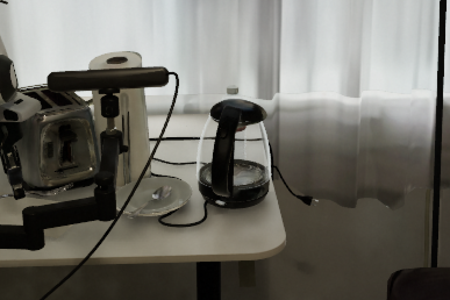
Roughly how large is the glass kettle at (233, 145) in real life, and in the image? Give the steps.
True span ≈ 21.7 cm
Edge pixels: (233, 99), (233, 202)
Span in pixels = 202 − 99 = 103 px
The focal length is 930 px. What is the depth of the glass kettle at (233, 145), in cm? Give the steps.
Depth = focal length × true span ÷ span in pixels = 930 × 21.7 ÷ 103 = 195.9 cm
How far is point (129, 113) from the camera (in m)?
2.015
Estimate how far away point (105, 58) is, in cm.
203.9
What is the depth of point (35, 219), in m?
1.184
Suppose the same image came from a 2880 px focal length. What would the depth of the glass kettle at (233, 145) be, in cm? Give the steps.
Depth = focal length × true span ÷ span in pixels = 2880 × 21.7 ÷ 103 = 606.8 cm
